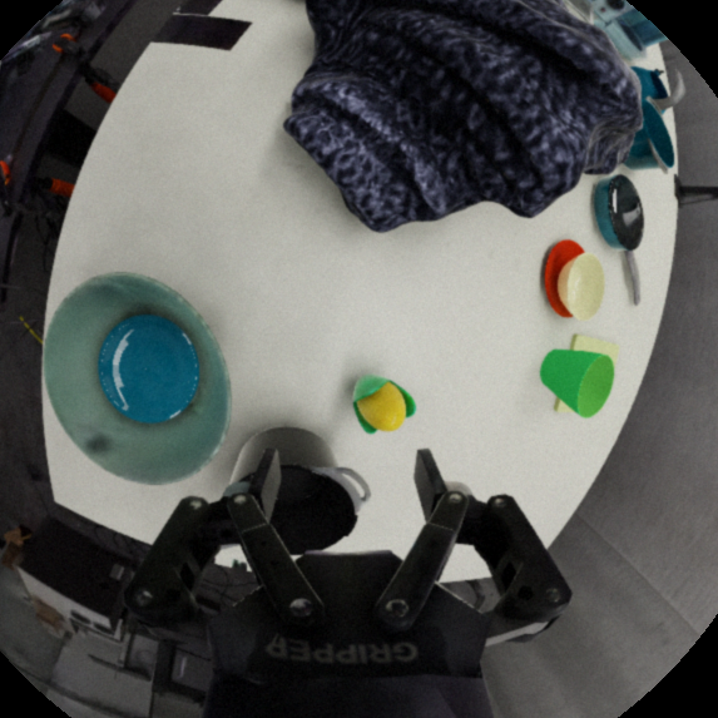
**Question:** Is it more than 20 centimetres from the camera to the blue plate near 157,377?
A. No B. Yes
**Answer:** B

**Question:** Tell me if the light green bowl near 87,311 is farther away than the small cream bowl near 588,291.
A. No B. Yes
**Answer:** A

**Question:** Is the point at 483,377 more distant from the camera than 56 centimetres?
A. No B. Yes
**Answer:** A

**Question:** Tell me: the green cup near 578,370 or the dark blue cloth near 509,87, which is nearer the camera?
A. the green cup B. the dark blue cloth
**Answer:** B

**Question:** I want to know how far the blue plate near 157,377 is from the dark blue cloth near 509,87.
A. 34.2 centimetres B. 73.6 centimetres C. 158.3 centimetres D. 340.5 centimetres
**Answer:** A

**Question:** depth of the point at 610,298
A. 56.5 centimetres B. 36.3 centimetres
**Answer:** B

**Question:** Which is more close to camera, the point at 296,343 or the point at 536,529?
A. the point at 536,529 B. the point at 296,343
**Answer:** B

